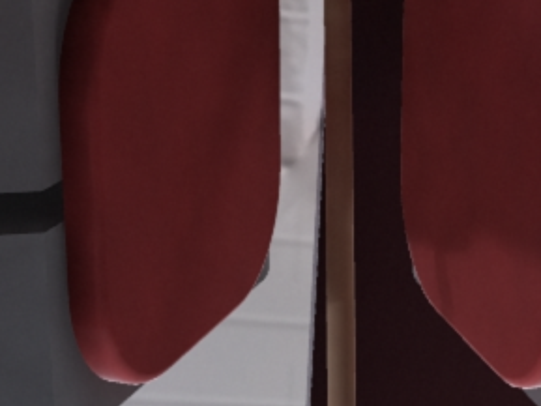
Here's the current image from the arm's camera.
Q1. Give the depth of the single bamboo skewer seen at 339,264 relative to the camera. Roughly is fine.
A1. Approximately 12 centimetres.

Q2. Give the depth of point 431,130 relative to the camera. Roughly is fine.
A2. Approximately 12 centimetres.

Q3. Give the depth of point 422,337 relative to the camera. Roughly is fine.
A3. Approximately 160 centimetres.

Q4. Give the depth of point 427,111 relative to the camera. Roughly is fine.
A4. Approximately 12 centimetres.

Q5. Give the depth of point 51,300 relative to the camera. Roughly is fine.
A5. Approximately 11 centimetres.

Q6. Give the depth of point 281,236 relative to the camera. Roughly is fine.
A6. Approximately 154 centimetres.

Q7. Pick the farther one: point 534,8 or point 500,386.
A7. The more distant is point 500,386.

Q8. What's the length of the vector from point 51,300 to point 427,111? Roughly is fine.
A8. 3 centimetres or so.

